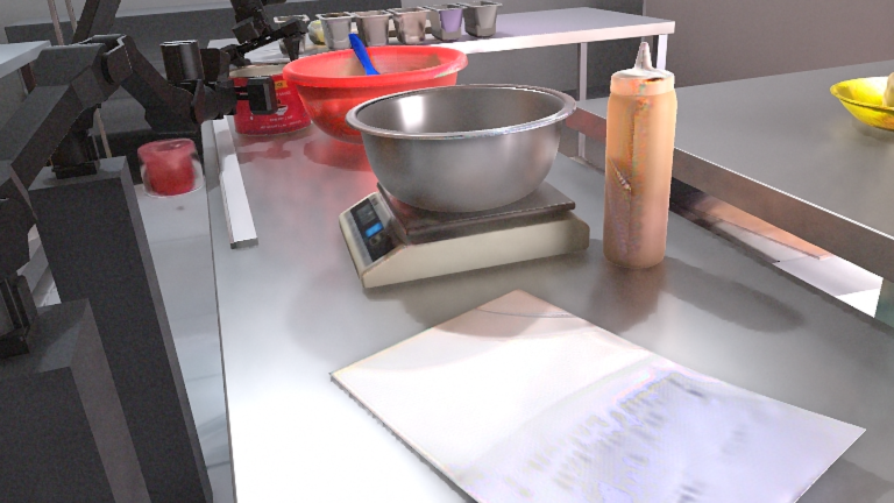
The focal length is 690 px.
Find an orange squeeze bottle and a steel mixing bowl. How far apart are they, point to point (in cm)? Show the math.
Orange squeeze bottle: pixel (640, 141), depth ≈ 64.9 cm
Steel mixing bowl: pixel (459, 133), depth ≈ 62.4 cm
Difference across the image ≈ 17.2 cm
Depth difference = 64.9 - 62.4 = 2.5 cm
Straight-line distance = sqrt(difference across the image^2 + depth difference^2) = sqrt(17.2^2 + 2.5^2) = 17.4 cm
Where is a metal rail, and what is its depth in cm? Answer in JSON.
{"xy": [231, 177], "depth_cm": 103.1}
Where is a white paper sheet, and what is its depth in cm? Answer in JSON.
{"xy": [654, 419], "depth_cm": 48.0}
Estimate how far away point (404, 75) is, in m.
1.083
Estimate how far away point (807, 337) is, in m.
0.576
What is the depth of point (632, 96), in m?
0.639
